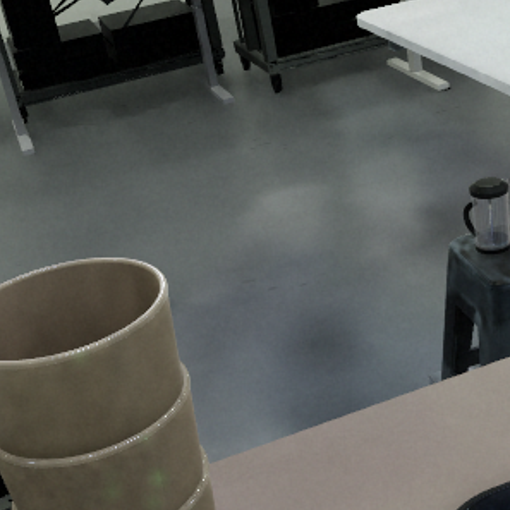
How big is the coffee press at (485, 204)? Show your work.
Real span ≈ 15.0 cm
Edge pixels: (484, 176), (489, 254)
Span in the image = √((489 - 484)² + (254 - 176)²) = 78 px
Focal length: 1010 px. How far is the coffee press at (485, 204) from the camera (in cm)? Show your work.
Distance from the camera = focal length × real span / span in the image = 1010 × 15.0 / 78 = 194.2 cm
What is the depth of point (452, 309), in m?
2.073
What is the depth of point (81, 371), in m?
0.376
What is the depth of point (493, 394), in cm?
77.1
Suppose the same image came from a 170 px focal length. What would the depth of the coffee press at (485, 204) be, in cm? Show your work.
Distance from the camera = focal length × real span / span in the image = 170 × 15.0 / 78 = 32.7 cm
